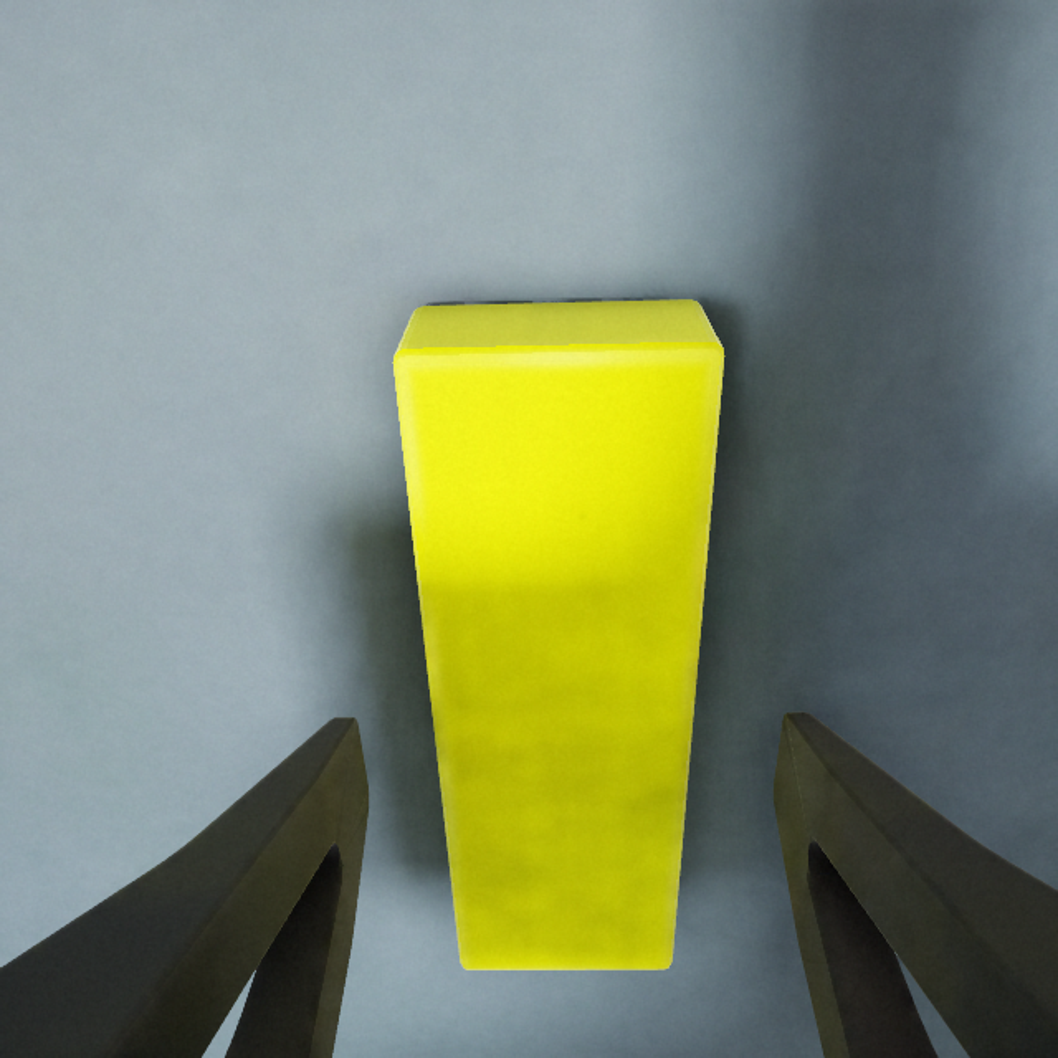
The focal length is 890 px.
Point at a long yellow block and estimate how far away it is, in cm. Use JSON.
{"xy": [561, 462], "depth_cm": 8.5}
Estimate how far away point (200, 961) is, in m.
0.064
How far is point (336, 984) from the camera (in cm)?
9.7
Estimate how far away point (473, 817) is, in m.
0.111
